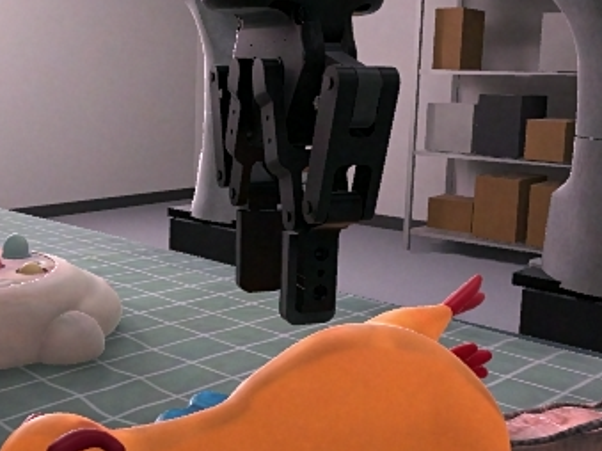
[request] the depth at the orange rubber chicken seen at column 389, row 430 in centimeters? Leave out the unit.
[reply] 35
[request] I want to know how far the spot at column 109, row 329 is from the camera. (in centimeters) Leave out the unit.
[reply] 61
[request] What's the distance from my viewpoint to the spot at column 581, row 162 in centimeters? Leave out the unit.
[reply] 81
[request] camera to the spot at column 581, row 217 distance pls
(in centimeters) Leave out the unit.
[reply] 81
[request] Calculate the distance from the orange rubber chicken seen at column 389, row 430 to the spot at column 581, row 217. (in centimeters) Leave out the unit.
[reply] 52
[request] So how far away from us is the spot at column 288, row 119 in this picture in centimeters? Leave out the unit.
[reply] 33
